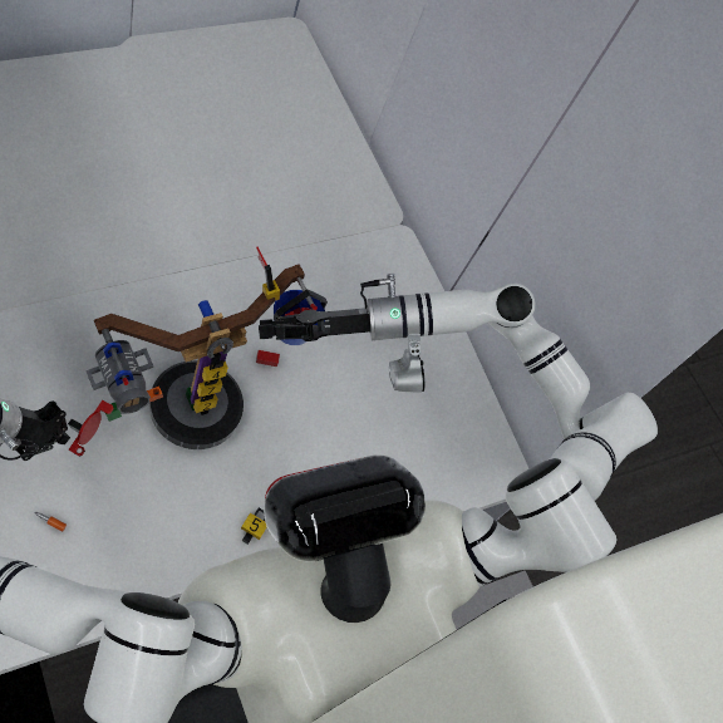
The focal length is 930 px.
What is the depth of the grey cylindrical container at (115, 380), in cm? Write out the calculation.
Real span ≈ 9.6 cm
Edges: (93, 389), (153, 365)
Apparent span = √((153 - 93)² + (389 - 365)²) = 65 px
Depth = focal length · real span / apparent span = 930 · 9.6 / 65 = 137.4 cm
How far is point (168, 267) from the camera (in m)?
1.740
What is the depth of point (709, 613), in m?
0.489
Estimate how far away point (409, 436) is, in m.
1.665
